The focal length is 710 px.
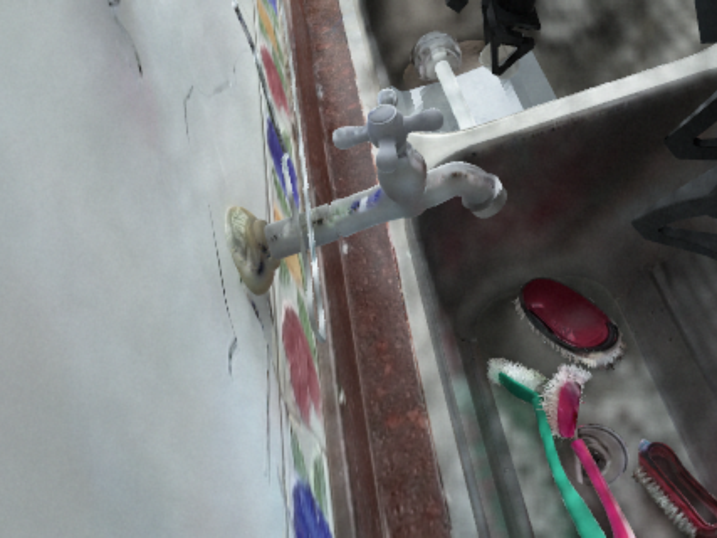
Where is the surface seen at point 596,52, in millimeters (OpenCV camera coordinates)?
(334, -302, 978)

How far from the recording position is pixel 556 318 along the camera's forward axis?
31.70 inches

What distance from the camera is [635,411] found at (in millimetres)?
749

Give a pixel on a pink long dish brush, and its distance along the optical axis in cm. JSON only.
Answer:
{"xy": [561, 426], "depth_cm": 73.5}

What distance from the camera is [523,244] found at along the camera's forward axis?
86.3 cm

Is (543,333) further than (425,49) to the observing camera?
No

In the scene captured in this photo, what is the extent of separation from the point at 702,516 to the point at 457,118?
2.133 ft

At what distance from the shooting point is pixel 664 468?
704mm

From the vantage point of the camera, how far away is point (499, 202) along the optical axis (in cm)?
44.0

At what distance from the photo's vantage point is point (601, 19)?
3.225 feet

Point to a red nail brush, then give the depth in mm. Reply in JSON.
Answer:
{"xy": [660, 493], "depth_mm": 671}

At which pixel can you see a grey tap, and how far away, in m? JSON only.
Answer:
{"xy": [390, 199], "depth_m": 0.425}

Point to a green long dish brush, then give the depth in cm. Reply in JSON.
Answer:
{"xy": [533, 387], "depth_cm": 77.3}

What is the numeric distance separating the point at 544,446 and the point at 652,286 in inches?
8.87

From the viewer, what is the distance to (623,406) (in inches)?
29.87

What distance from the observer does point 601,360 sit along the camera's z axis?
786 mm

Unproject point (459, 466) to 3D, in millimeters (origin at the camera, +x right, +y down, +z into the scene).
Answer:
(77, 150, 535)

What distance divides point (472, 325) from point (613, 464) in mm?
234

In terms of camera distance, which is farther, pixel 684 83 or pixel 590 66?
pixel 590 66

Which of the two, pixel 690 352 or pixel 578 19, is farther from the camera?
pixel 578 19
